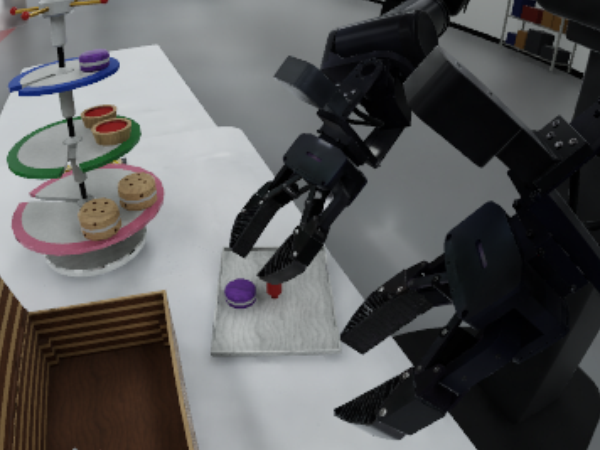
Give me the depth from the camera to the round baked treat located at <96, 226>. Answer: 51.2 centimetres
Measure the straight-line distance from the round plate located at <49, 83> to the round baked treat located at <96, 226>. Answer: 17.2 centimetres
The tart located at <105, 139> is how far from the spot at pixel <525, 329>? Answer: 48.5 centimetres
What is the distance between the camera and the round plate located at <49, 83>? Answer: 45.8 centimetres
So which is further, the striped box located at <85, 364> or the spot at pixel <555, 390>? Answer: the spot at pixel <555, 390>
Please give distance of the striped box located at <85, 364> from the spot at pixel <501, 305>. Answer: 41.8 centimetres
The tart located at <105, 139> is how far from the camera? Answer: 52.3 centimetres
